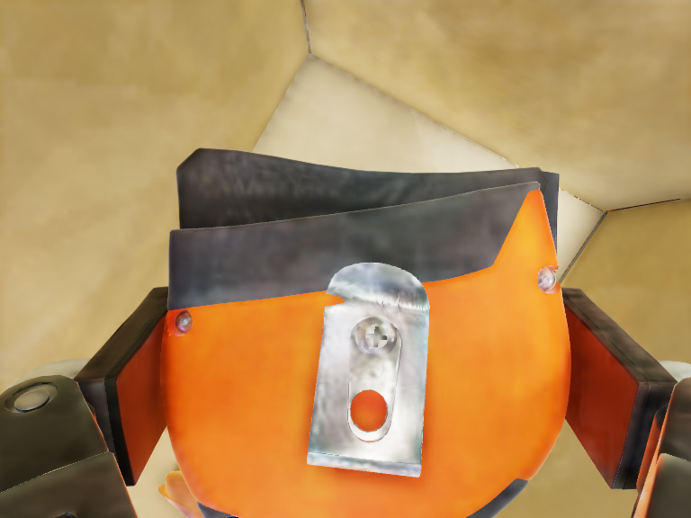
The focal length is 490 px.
Q1. In this picture, how far from the camera is the orange measuring tape near x=404, y=280?
A1. That's 0.088 m.

Q2. In this picture, how far from the camera is point x=469, y=123?
A2. That's 0.270 m.

Q3. In this picture, how far from the camera is point x=627, y=188?
A3. That's 0.247 m.

